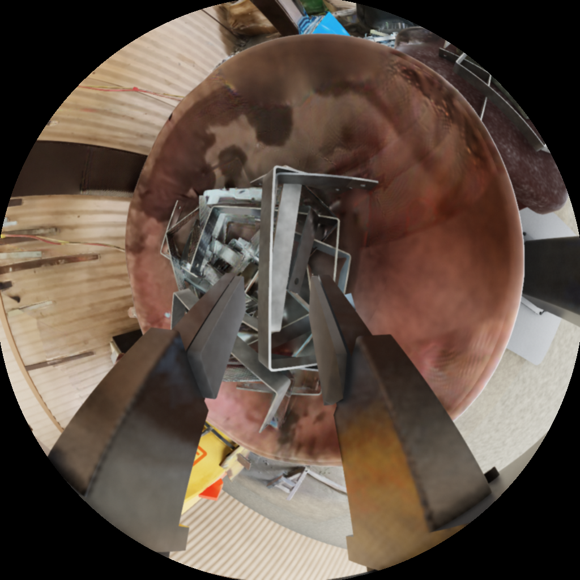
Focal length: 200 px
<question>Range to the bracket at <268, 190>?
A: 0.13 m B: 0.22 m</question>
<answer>A: 0.13 m</answer>
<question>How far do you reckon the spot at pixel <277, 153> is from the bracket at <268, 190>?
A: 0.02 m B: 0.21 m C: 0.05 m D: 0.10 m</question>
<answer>D: 0.10 m</answer>
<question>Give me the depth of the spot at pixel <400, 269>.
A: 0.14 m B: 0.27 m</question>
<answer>A: 0.14 m</answer>
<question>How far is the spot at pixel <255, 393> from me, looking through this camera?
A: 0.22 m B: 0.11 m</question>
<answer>A: 0.22 m</answer>
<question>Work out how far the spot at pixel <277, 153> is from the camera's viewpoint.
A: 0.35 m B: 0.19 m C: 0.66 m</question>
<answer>B: 0.19 m</answer>
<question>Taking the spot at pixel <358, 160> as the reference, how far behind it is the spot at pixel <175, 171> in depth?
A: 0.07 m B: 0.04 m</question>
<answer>A: 0.07 m</answer>
